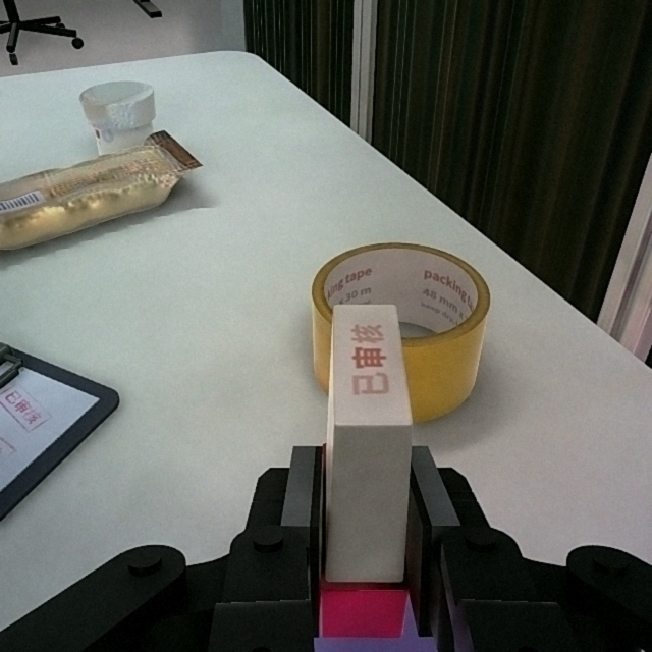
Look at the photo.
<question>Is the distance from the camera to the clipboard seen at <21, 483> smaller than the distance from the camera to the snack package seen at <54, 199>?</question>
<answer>Yep.</answer>
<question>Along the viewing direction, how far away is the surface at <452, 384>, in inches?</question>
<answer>Looks like 11.7 inches.</answer>
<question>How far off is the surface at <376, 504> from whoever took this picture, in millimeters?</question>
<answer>Roughly 109 millimeters from the viewpoint.</answer>
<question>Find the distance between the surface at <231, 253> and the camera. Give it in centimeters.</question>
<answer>It's about 42.8 centimeters away.</answer>
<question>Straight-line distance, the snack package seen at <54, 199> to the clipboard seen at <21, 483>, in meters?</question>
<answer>roughly 0.223 meters</answer>
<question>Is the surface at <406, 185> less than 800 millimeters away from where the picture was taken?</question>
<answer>Yep.</answer>
